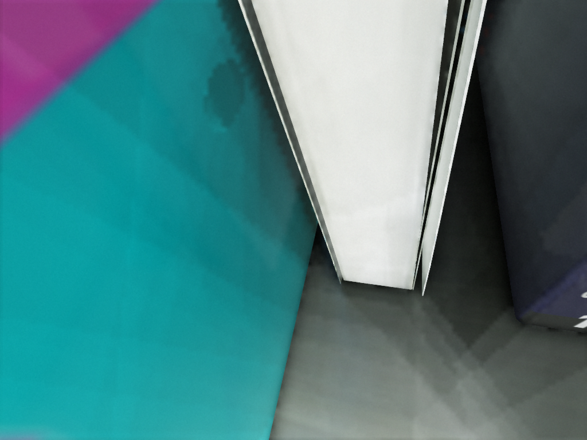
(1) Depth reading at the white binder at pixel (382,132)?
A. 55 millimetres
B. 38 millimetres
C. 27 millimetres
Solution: A
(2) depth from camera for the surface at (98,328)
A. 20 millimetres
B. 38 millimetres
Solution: B
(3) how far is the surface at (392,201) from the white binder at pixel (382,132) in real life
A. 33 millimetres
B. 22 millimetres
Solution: B
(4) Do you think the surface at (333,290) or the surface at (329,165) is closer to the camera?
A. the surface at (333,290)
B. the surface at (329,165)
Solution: B
